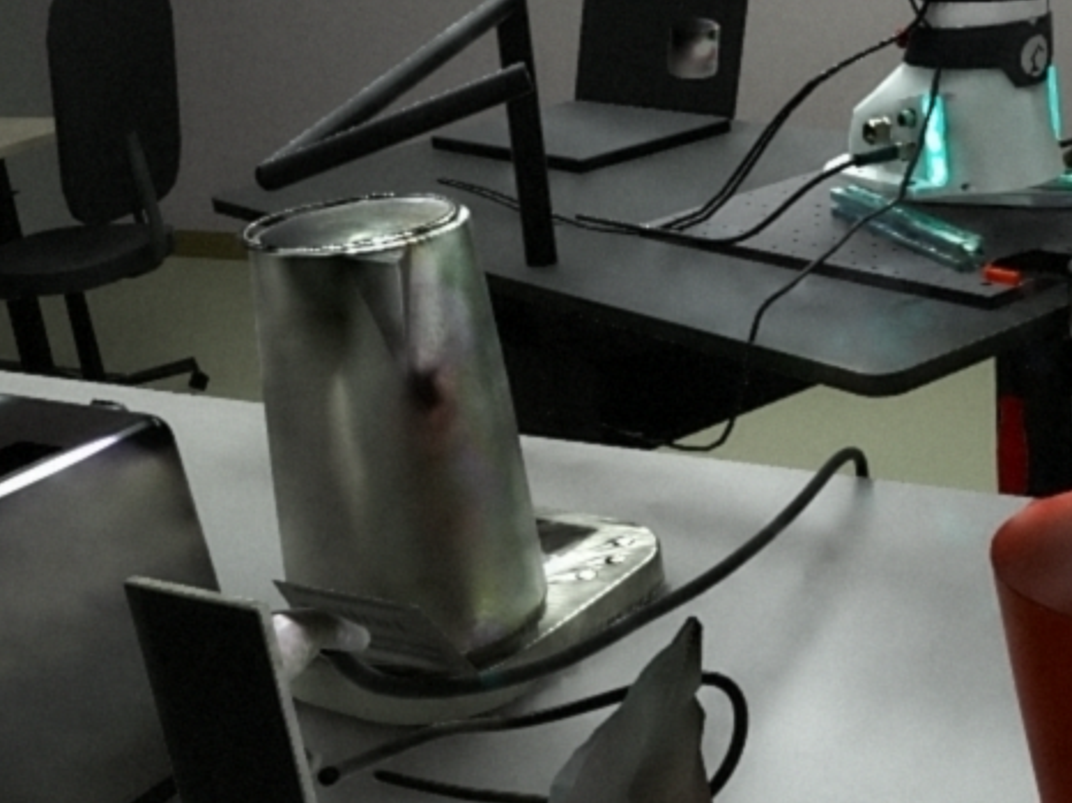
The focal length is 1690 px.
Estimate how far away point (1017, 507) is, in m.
1.052
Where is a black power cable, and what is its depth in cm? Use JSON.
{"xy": [714, 576], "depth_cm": 86.6}
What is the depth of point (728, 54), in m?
2.111
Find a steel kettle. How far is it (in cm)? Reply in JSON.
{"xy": [412, 433], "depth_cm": 84.3}
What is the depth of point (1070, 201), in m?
1.558
